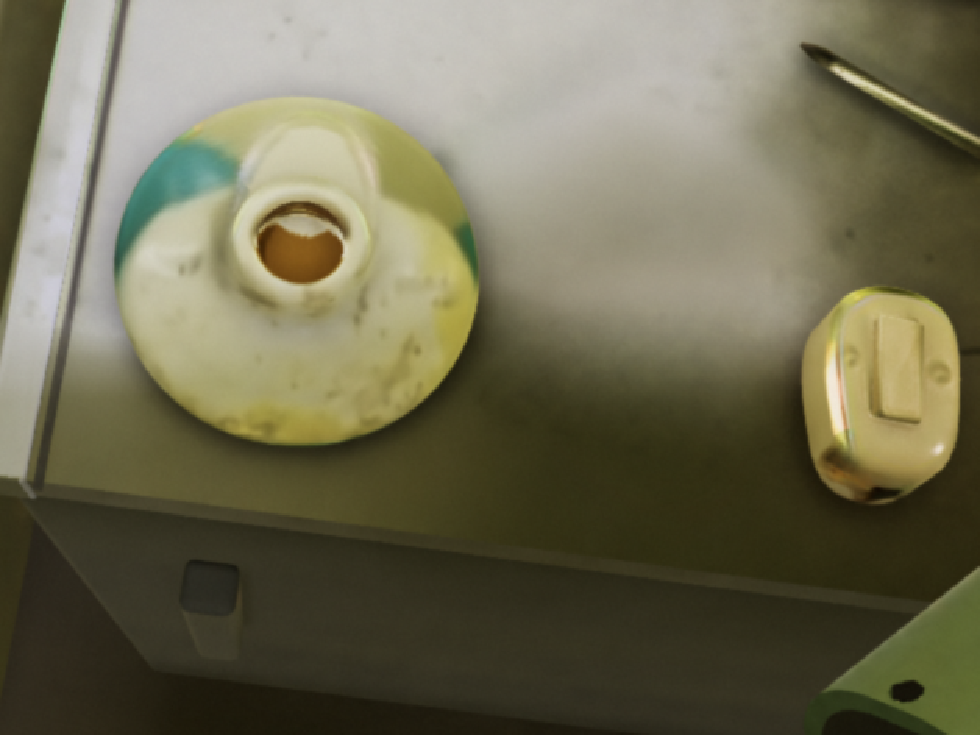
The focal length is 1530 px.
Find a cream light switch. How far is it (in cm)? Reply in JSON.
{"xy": [866, 406], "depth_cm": 45.3}
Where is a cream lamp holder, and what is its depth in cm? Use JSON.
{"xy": [356, 292], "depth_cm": 46.1}
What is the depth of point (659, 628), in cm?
61.1
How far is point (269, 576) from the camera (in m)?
0.61
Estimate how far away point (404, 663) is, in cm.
88.0
